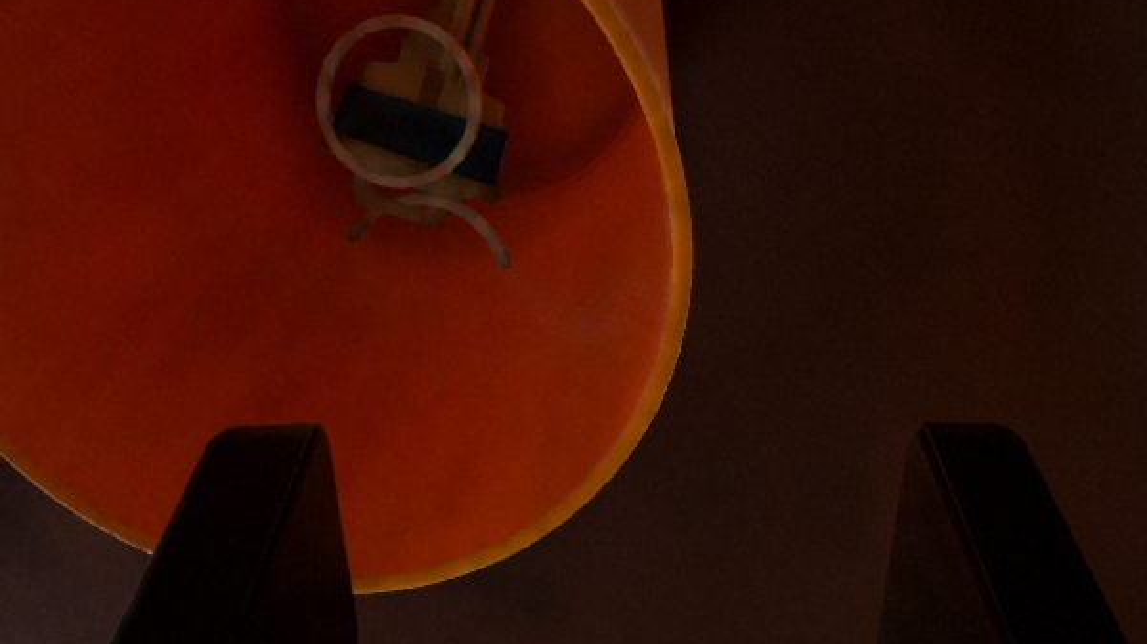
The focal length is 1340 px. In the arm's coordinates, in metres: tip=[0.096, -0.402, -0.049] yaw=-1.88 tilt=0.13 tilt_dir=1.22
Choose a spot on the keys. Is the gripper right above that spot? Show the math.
Keys: pixel (448, 115)
Going straight down, the gripper lands at: (674, 232)
Offset right in the picture ≈ -0.035 m
Offset up in the picture ≈ -0.007 m, ignoring height (the point only appears above the landing spot because of the viewpoint)
Picture right, in the arm's axes = (cos(yaw), sin(yaw)) = (cos(-1.88), sin(-1.88)) = (-0.304, -0.953)
Picture up, in the arm's axes = (-sin(yaw), cos(yaw)) = (0.953, -0.304)
Move = offset right · picture right + offset up · picture up = -0.035 · (-0.304, -0.953) + (-0.007) · (0.953, -0.304) = (0.004, 0.035) m
Target = tip + move = (0.096, -0.402) + (0.004, 0.035) = (0.100, -0.367) m
Length of the move = √(0.004² + 0.035²) = 0.035 m
Lined up (within 0.02 m)? 0.035 ≥ 0.02, so no
